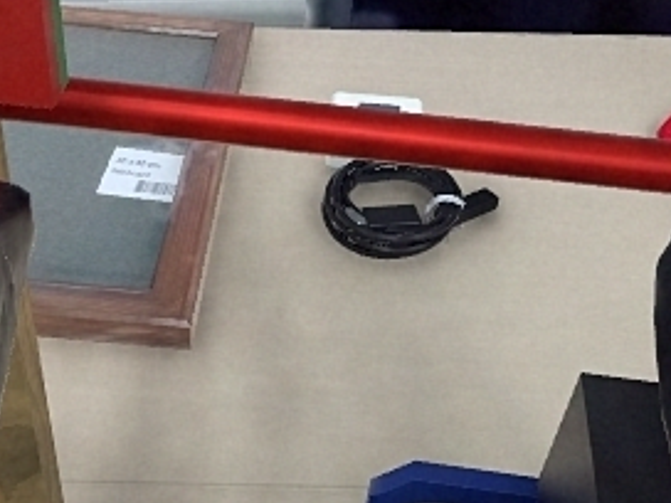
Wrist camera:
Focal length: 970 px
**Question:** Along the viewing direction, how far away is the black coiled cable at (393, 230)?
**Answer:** approximately 45.7 cm

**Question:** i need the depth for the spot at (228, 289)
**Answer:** approximately 43.7 cm

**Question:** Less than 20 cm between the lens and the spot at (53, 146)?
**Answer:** nope

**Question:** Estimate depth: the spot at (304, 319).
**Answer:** approximately 42.7 cm

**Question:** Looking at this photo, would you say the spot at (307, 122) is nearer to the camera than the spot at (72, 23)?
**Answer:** yep

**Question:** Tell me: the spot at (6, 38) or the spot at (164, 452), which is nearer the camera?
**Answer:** the spot at (6, 38)

